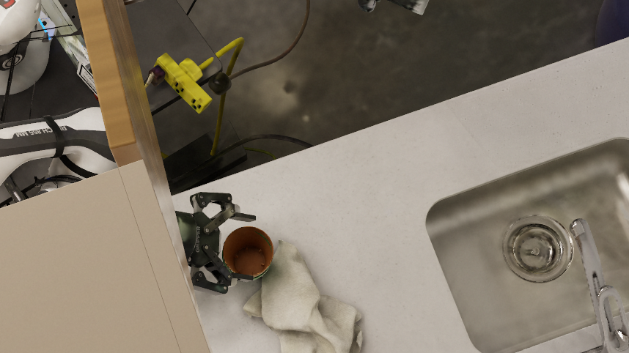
<question>Would you mind estimating how wide the sink strainer at (x=540, y=255) is?
(a) 0.14 m
(b) 0.24 m
(c) 0.08 m</question>
<answer>(c) 0.08 m</answer>
<question>When you look at this picture and think about how far things are from the camera, which would you say is nearer, the sink strainer at (x=540, y=255) or the faucet handle at (x=617, y=349)?
(a) the sink strainer
(b) the faucet handle</question>
<answer>(b) the faucet handle</answer>
<question>How far from the camera would you say the off-white towel at (x=307, y=330) is?
(a) 1.33 m
(b) 2.15 m
(c) 0.82 m
(d) 0.51 m</question>
<answer>(b) 2.15 m</answer>
